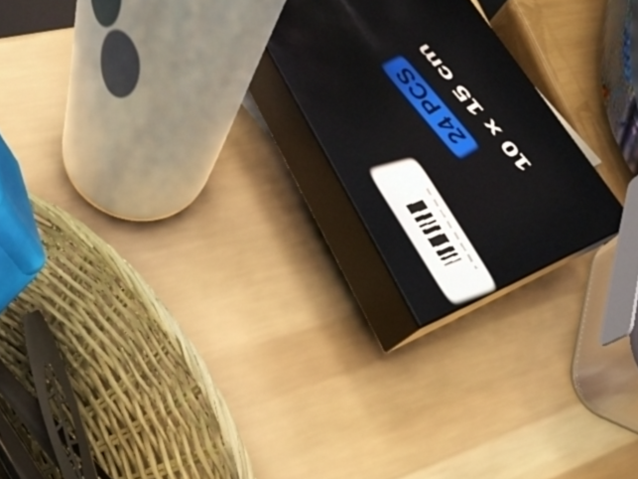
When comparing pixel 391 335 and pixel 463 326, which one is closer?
pixel 391 335

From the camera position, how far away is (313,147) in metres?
0.392

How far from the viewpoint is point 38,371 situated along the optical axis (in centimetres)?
33.7

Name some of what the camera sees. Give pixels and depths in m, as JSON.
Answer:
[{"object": "white bottle", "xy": [141, 153], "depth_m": 0.341}, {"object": "black box", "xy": [467, 137], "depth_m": 0.420}]

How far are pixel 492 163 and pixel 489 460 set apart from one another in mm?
139

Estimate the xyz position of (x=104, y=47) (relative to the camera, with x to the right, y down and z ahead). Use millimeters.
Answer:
(-72, -65, 293)

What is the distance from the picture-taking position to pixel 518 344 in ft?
1.466

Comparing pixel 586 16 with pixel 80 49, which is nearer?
pixel 80 49

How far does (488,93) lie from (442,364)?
0.440ft

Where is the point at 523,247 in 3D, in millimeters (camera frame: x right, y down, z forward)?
(92, 4, 404)

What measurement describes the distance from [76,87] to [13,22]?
1.302 metres

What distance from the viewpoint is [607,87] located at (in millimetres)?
521

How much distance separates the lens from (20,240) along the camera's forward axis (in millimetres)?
157

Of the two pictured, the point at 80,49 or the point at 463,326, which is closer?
the point at 80,49

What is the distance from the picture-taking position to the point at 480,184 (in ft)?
1.346

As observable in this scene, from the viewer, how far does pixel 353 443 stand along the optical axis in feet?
1.302

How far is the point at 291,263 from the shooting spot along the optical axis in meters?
0.422

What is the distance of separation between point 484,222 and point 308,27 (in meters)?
0.122
